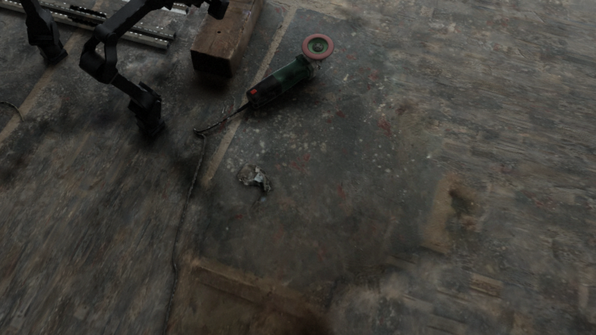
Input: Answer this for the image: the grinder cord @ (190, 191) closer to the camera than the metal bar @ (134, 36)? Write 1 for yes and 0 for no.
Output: 1
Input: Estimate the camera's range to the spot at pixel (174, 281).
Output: 4.7 feet
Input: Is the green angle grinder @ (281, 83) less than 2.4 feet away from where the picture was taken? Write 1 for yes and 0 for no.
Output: 0
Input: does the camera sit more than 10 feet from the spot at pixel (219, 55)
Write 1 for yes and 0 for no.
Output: 0
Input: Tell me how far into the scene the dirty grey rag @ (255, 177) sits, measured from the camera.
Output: 5.2 feet
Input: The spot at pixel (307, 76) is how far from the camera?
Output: 5.7 feet
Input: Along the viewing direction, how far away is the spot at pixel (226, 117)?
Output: 5.5 feet
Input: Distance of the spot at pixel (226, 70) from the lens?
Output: 5.7 feet
